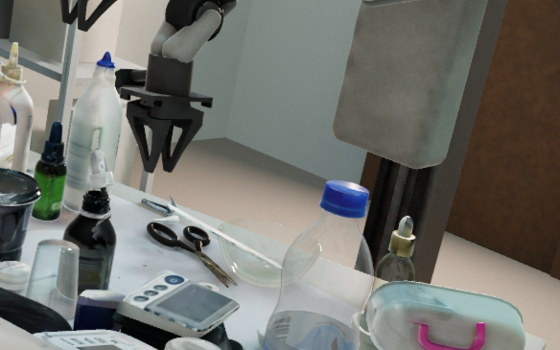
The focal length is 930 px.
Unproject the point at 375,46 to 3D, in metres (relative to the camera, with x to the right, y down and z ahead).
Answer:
(0.139, -0.187, 1.349)

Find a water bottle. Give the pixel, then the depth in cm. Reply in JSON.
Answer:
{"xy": [341, 278], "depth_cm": 63.2}

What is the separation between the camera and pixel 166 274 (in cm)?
82.3

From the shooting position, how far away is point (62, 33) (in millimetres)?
2878

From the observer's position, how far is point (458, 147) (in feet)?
4.902

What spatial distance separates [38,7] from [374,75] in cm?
186.2

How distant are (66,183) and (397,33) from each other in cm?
52.0

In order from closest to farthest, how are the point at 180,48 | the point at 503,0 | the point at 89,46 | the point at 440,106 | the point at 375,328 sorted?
the point at 375,328, the point at 180,48, the point at 440,106, the point at 503,0, the point at 89,46

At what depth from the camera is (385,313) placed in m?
0.796

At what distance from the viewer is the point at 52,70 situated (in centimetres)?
278.7

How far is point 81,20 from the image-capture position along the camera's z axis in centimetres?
131.0

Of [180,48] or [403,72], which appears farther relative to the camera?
[403,72]

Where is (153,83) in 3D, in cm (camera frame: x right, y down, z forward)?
(-15.4, -11.1, 113.3)

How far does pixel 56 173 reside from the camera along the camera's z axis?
105.0 cm

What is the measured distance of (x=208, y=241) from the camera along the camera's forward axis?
3.580ft

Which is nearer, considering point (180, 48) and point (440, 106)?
point (180, 48)

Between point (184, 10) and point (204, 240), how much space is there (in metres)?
0.282

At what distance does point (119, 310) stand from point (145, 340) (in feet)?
0.122
